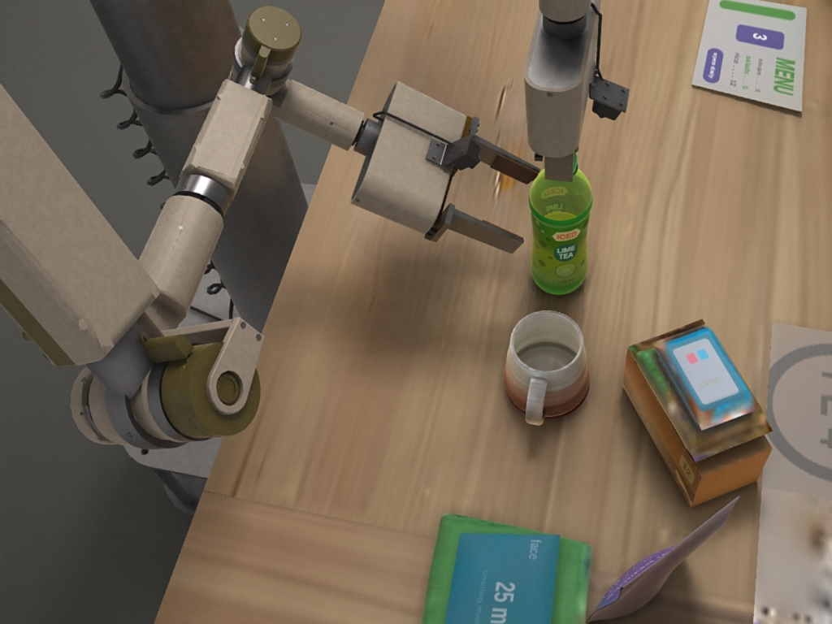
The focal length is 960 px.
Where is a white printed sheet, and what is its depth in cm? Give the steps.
Position in the image: (749, 67)
Edges: (701, 38), (804, 60)
Size in the image = sqrt((804 - 701)^2 + (60 - 38)^2) = 105 px
Actual size: about 13.4 cm
Distance = focal length * actual size / size in the image = 960 * 13.4 / 105 = 122.5 cm
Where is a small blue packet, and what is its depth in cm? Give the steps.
Position in the image: (721, 390)
Edges: (681, 333), (730, 419)
Size in the image = sqrt((730 - 681)^2 + (419 - 333)^2) = 99 px
Actual size: about 9.6 cm
Distance = focal length * actual size / size in the image = 960 * 9.6 / 99 = 93.1 cm
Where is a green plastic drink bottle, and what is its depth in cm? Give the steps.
Position in the image: (565, 271)
Edges: (532, 230), (588, 228)
Size in the image = sqrt((588 - 532)^2 + (230 - 228)^2) = 56 px
Actual size: about 5.9 cm
Distance = focal length * actual size / size in the image = 960 * 5.9 / 56 = 101.1 cm
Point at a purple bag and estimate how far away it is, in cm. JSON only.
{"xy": [631, 593], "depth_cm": 82.4}
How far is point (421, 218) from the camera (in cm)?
95.2
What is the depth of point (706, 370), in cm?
87.6
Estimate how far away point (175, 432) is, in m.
0.661
